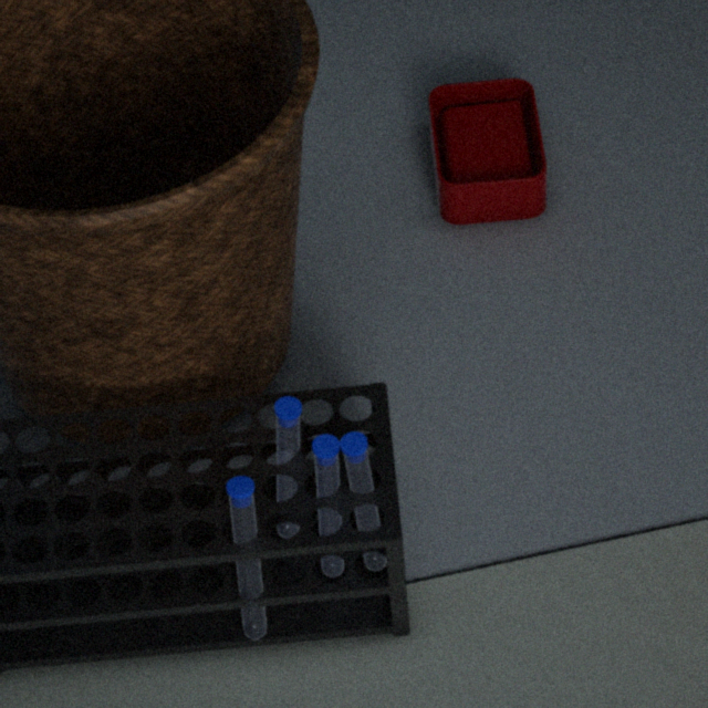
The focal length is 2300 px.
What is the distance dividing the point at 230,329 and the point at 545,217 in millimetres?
294

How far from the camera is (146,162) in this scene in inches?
61.32

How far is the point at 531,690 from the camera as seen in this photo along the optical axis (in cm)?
134.3

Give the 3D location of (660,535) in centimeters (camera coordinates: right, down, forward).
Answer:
(18.8, 11.2, 141.1)

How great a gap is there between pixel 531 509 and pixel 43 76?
1.385ft

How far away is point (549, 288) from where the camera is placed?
1554 mm

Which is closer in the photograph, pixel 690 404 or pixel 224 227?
pixel 224 227

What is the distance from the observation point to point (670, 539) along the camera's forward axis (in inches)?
55.45

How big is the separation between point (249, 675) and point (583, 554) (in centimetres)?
21.7

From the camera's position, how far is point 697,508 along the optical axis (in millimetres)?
1423

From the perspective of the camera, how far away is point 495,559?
1408 millimetres

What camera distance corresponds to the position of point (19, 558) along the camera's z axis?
4.654 feet

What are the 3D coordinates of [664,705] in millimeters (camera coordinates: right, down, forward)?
(179, 203, 1330)

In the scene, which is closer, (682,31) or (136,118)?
(136,118)

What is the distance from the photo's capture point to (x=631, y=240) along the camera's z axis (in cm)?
157.8

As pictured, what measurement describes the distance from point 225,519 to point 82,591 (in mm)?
130

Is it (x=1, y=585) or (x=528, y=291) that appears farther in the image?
(x=528, y=291)
